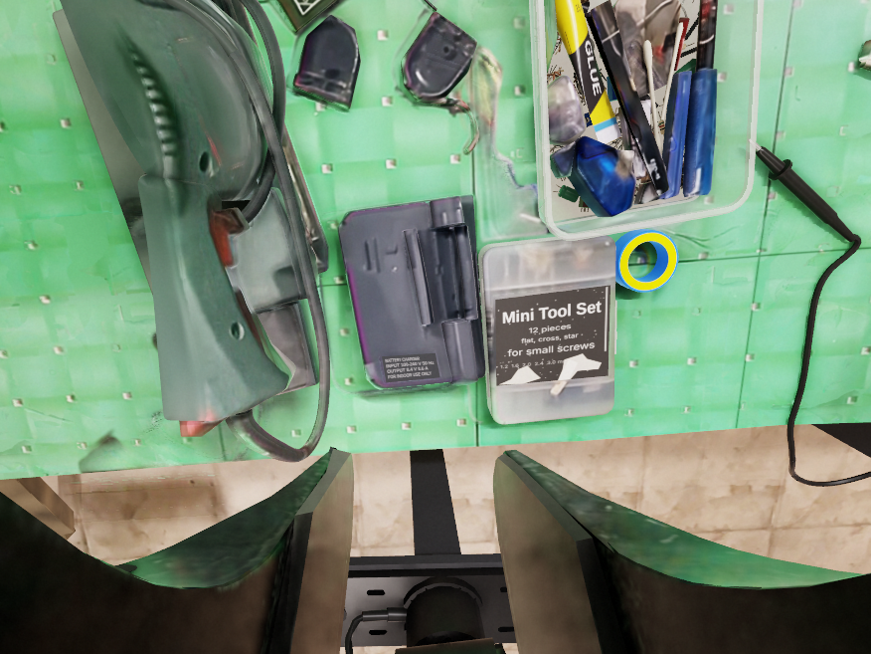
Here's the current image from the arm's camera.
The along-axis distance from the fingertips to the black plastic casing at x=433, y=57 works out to 12.4 in.
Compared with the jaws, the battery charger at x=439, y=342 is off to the right.
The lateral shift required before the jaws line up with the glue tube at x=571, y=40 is 3.8 in right.
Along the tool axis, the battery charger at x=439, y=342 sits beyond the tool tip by 8.5 in.
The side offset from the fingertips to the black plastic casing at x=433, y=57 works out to 0.7 in right.
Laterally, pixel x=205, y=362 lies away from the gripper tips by 4.2 in left.
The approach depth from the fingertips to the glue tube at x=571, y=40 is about 11.8 in.
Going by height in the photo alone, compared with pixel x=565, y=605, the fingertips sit higher.
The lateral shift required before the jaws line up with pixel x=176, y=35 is 4.4 in left.
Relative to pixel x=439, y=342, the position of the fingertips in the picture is lower.
